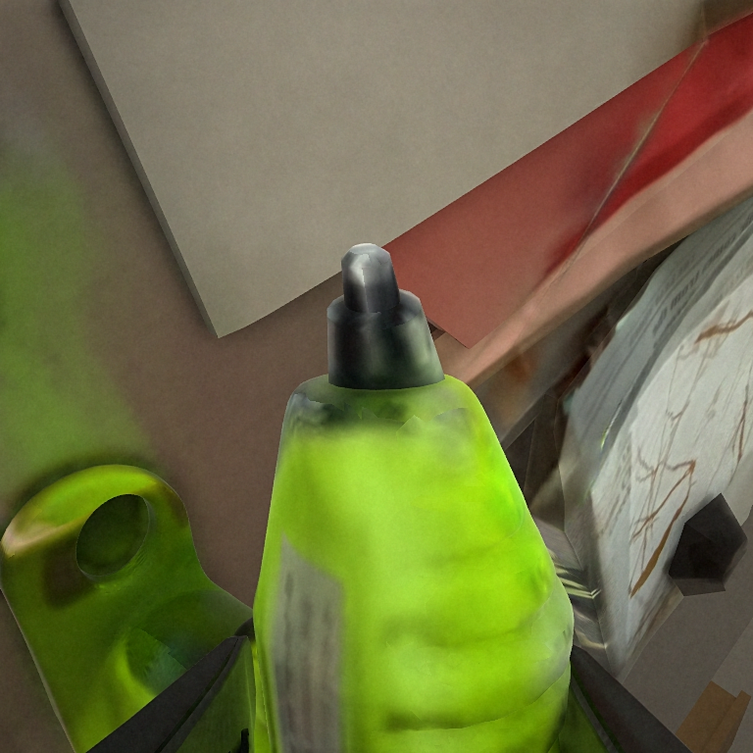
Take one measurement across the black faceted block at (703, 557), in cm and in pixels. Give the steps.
Real size ≈ 6.9 cm
Edges: (674, 582), (741, 527)
Apparent size = √((741 - 674)² + (582 - 527)²) = 87 px
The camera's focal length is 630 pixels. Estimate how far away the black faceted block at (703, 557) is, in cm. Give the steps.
Distance = focal length · real size / apparent size = 630 · 6.9 / 87 = 50.0 cm
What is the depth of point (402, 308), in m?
0.072
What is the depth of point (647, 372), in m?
0.355
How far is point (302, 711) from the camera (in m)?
0.071
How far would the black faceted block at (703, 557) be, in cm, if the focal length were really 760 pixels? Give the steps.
Distance = focal length · real size / apparent size = 760 · 6.9 / 87 = 60.3 cm
